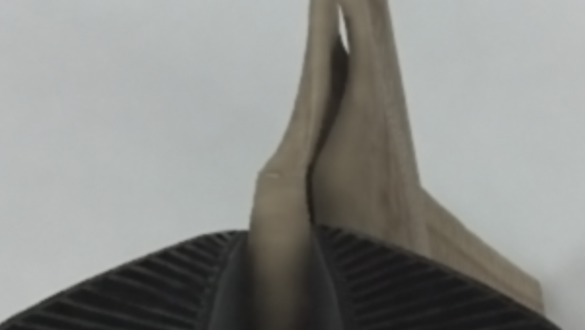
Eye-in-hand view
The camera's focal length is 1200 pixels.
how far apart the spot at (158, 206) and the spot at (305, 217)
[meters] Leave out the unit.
0.454
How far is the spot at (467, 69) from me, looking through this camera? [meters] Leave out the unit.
0.619
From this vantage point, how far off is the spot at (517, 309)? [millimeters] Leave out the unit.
153
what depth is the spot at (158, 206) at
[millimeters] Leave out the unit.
631
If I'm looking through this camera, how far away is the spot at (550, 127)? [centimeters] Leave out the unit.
60.3
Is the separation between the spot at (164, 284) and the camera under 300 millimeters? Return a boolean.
True
